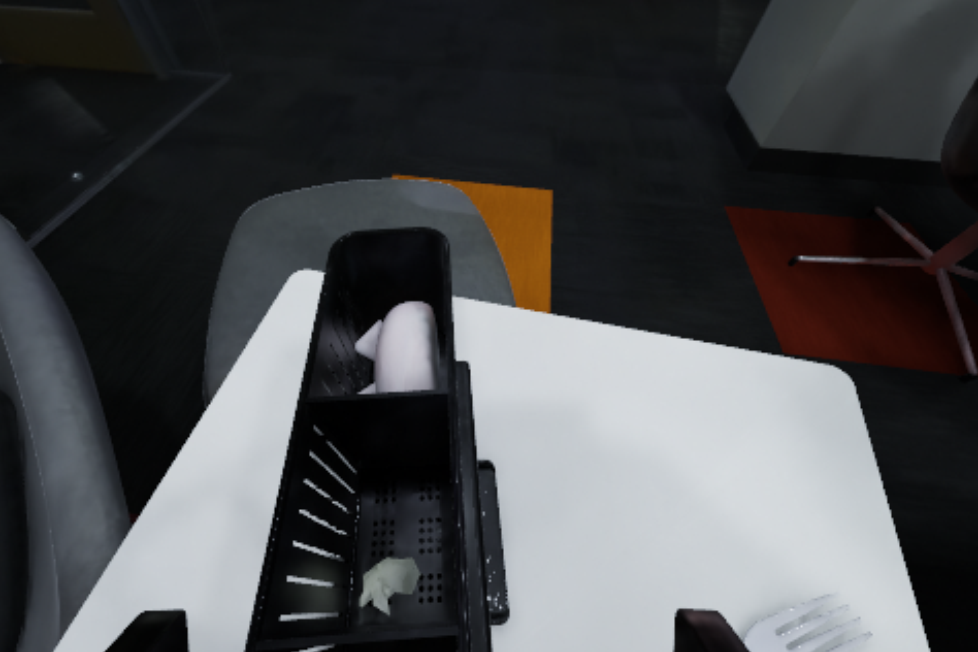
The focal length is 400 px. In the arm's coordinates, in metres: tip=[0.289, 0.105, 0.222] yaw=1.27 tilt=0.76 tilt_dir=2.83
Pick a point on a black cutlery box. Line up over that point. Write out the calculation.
Black cutlery box: pixel (448, 646)
Going straight down, the gripper lands at: (446, 600)
Error right in the image ≈ 0.002 m
Error up in the image ≈ -0.016 m
Image right, in the arm's axes = (cos(yaw), sin(yaw)) = (cos(1.27), sin(1.27)) = (0.296, 0.955)
Image up, in the arm's axes = (-sin(yaw), cos(yaw)) = (-0.955, 0.296)
Move = error right × image right + error up × image up = 0.002 × (0.296, 0.955) + (-0.016) × (-0.955, 0.296) = (0.016, -0.003) m
Goal = tip + move = (0.289, 0.105) + (0.016, -0.003) = (0.305, 0.102) m
Length of the move = √(0.016² + (-0.003)²) = 0.016 m
Already lined up (within 0.02 m)? 0.016 < 0.02, so yes
